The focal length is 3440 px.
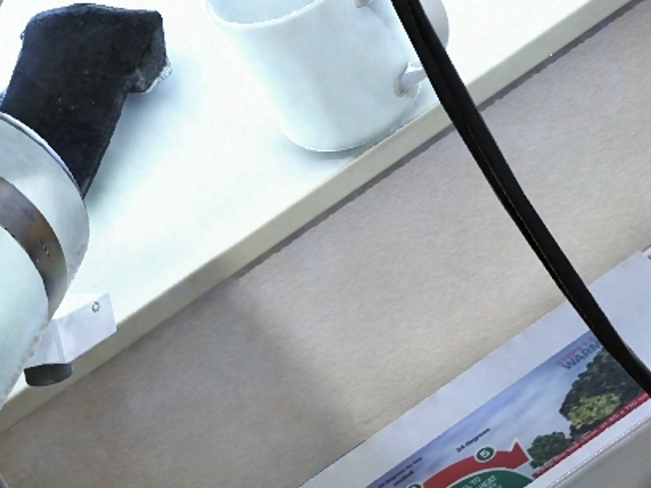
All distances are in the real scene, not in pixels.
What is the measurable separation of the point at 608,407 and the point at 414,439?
0.373ft

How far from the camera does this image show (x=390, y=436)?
188.5cm

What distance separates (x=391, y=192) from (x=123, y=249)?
145 millimetres

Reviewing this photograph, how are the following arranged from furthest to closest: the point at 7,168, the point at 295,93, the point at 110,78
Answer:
1. the point at 110,78
2. the point at 295,93
3. the point at 7,168

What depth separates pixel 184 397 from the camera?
1828 mm

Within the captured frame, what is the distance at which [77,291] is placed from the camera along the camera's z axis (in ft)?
5.938

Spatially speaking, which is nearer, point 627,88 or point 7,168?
point 7,168

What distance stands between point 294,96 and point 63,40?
0.187 m

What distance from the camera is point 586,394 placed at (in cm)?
184.3

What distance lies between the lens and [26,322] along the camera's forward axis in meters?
1.290

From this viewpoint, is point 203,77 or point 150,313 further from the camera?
point 203,77

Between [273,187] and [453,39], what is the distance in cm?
12.9

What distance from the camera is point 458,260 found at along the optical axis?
6.128ft

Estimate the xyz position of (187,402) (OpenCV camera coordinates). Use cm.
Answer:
(-7.3, 8.4, 183.0)

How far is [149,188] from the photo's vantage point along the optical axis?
185.2 cm

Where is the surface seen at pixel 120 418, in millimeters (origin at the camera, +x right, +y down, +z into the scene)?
(-108, 92, 1815)

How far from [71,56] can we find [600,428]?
1.171ft

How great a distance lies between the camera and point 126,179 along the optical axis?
1868mm

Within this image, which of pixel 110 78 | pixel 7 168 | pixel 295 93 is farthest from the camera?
pixel 110 78

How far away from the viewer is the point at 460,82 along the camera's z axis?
1005mm

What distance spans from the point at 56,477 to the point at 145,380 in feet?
0.229

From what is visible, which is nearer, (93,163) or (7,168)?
(7,168)

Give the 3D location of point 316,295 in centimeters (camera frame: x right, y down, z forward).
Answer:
(-0.5, 2.8, 183.7)
